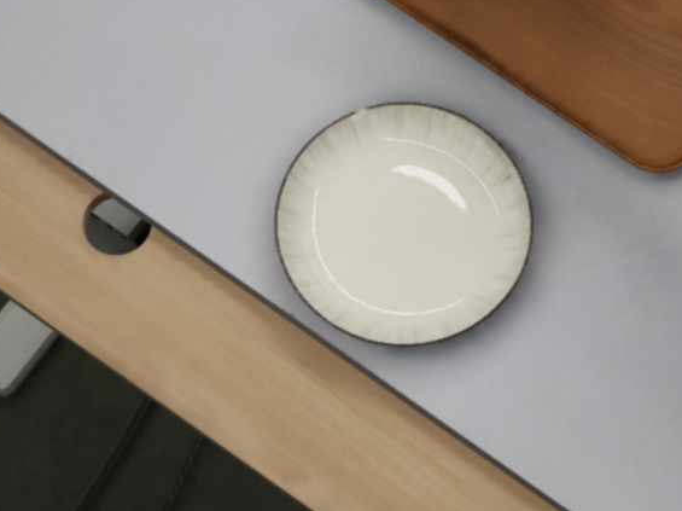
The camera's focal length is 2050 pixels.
The white plate has a width of 0.2 m.
Measured from the camera, the white plate is 1.5 m away.
